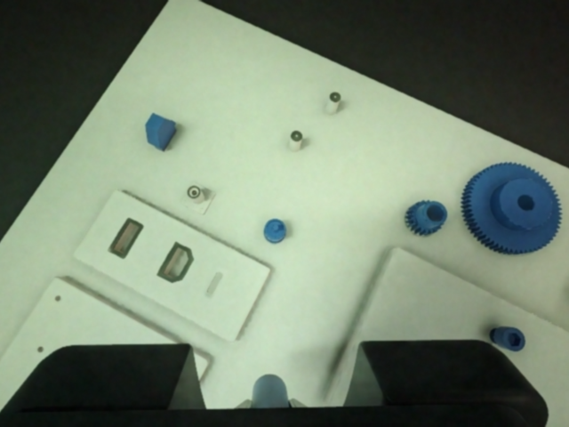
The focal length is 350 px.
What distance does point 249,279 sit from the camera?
218 millimetres

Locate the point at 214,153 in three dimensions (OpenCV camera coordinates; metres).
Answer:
(-0.049, -0.042, 0.245)

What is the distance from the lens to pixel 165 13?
0.268m

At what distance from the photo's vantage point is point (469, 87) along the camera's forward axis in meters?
0.274

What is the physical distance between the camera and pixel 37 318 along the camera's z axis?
207 millimetres

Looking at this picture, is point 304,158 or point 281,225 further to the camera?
point 304,158

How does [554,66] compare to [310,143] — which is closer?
[310,143]

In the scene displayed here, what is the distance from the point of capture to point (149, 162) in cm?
24.1

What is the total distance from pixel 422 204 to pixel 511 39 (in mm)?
169

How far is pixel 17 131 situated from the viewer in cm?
25.0

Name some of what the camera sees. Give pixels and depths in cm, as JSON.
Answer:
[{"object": "small blue gear", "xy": [435, 215], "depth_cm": 23.2}, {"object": "small round blue connector", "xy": [274, 233], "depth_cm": 22.1}, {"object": "small blue fastener", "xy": [512, 338], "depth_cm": 20.3}]

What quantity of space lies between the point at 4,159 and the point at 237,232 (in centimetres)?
17.8

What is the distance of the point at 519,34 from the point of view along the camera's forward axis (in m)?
0.285

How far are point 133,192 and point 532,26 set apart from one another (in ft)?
1.102

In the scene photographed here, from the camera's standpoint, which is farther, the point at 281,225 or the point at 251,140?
the point at 251,140

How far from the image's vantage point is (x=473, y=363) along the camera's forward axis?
46 millimetres

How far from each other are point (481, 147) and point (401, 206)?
0.249 ft

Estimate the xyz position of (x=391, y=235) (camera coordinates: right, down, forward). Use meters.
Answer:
(0.072, 0.015, 0.238)
